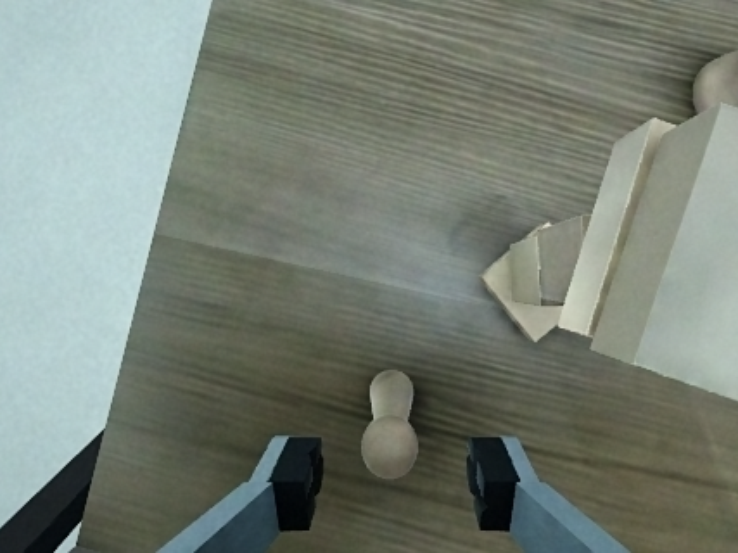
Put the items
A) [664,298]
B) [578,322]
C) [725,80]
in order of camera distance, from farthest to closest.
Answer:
1. [725,80]
2. [578,322]
3. [664,298]

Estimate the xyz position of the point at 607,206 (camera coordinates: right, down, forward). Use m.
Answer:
(0.071, -0.021, 0.079)

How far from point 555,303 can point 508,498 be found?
74 mm

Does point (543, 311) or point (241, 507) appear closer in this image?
point (241, 507)

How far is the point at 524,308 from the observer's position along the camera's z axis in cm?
14.3

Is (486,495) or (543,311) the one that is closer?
(486,495)

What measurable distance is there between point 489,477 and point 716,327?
6.3cm

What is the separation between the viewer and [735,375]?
5.4cm

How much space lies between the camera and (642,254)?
2.50 inches

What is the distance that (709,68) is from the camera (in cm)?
13.6

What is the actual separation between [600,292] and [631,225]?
19mm

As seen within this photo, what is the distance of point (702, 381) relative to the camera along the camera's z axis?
0.055 meters

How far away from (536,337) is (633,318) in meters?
0.090

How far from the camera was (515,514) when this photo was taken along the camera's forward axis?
74mm

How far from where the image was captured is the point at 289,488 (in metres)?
0.080

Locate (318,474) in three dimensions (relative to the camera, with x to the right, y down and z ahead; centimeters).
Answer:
(-1.4, 6.2, 9.3)

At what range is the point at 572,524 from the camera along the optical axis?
0.061 metres
